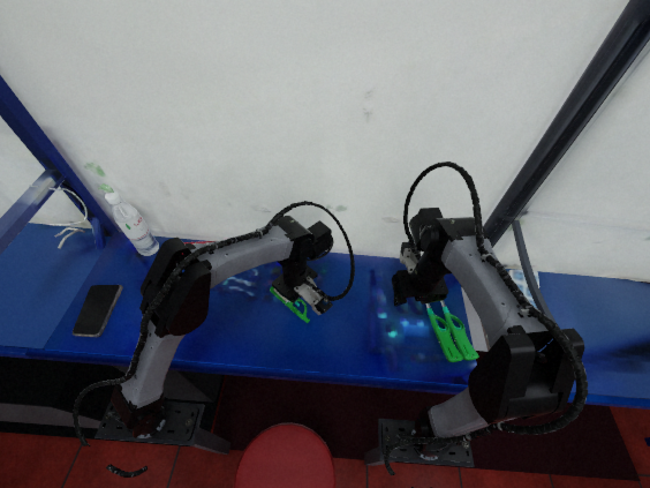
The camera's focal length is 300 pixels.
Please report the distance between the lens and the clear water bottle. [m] 0.827 m
